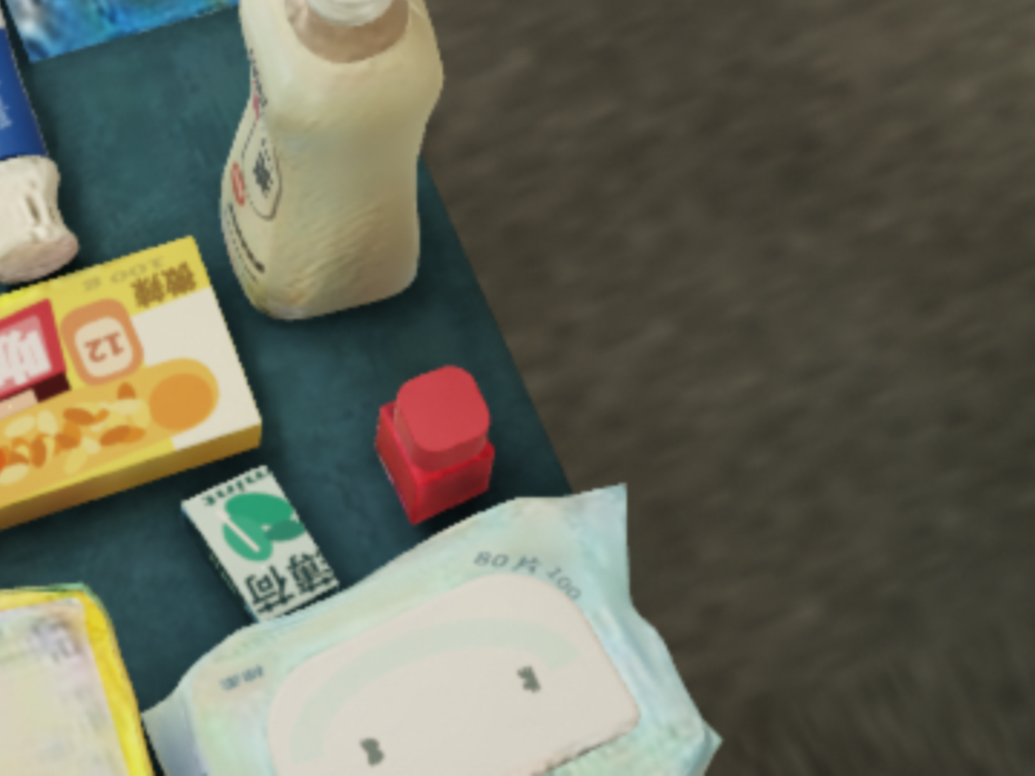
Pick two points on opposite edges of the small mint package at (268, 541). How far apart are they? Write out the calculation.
Physical size ≈ 3.4 cm
Edges: (215, 575), (301, 522)
Size in pixels = √((301 − 215)² + (575 − 522)²) = 101 px
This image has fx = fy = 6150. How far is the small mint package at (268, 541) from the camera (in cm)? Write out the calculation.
Distance = focal length × physical size / size in pixels = 6150 × 3.4 / 101 = 207.0 cm
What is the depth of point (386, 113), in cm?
200.6
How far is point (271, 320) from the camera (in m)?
2.15
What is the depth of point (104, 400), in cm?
211.1
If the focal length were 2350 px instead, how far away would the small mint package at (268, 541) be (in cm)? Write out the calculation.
Distance = focal length × physical size / size in pixels = 2350 × 3.4 / 101 = 79.1 cm
